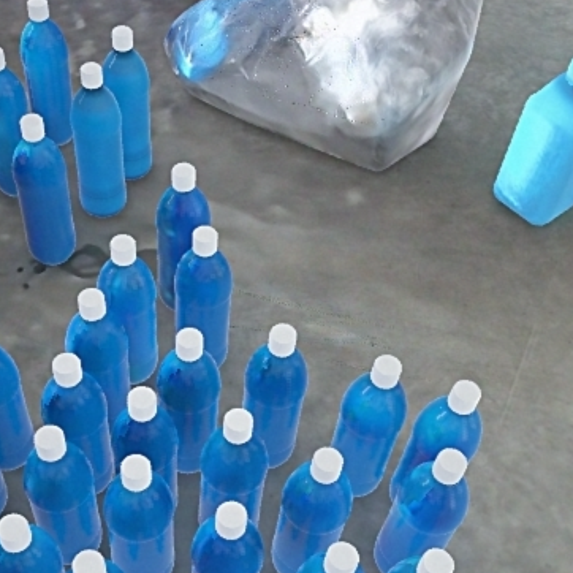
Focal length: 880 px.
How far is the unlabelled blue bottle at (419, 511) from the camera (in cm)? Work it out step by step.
Physical size ≈ 7.3 cm
Edge pixels: (394, 499), (455, 530)
Size in the image = sqrt((455 - 394)^2 + (530 - 499)^2) = 68 px
Distance = focal length * physical size / size in the image = 880 * 7.3 / 68 = 94.5 cm
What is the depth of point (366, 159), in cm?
152.8
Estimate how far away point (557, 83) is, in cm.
130.0
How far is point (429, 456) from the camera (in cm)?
101.2
